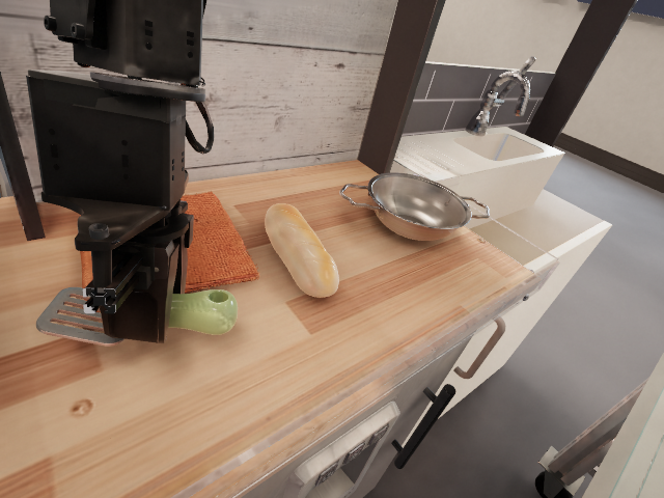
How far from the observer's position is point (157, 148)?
0.138 metres

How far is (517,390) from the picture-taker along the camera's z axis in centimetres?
88.3

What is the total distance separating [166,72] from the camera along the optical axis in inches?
5.24

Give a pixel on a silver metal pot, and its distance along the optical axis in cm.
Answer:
[418, 202], 37.7 cm

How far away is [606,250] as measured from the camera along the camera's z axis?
1.564m

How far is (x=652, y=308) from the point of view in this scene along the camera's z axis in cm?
127.9

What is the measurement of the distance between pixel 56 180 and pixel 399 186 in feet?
0.970

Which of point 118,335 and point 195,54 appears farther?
point 118,335

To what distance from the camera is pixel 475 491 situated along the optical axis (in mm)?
680

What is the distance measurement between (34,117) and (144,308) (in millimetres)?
83

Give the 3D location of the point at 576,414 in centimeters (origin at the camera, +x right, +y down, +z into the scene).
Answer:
(57.1, 38.7, 86.1)

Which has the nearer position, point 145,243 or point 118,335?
point 145,243

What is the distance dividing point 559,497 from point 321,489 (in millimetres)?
524

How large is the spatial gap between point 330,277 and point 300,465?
15.2 centimetres

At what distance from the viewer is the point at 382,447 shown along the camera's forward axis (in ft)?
1.472

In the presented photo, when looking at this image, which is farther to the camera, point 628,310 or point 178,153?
point 628,310

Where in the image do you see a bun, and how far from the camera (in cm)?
[303, 254], 24.6 cm

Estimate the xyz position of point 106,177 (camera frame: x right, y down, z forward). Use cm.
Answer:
(-8.6, -2.7, 14.0)

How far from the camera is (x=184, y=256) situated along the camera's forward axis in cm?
18.3
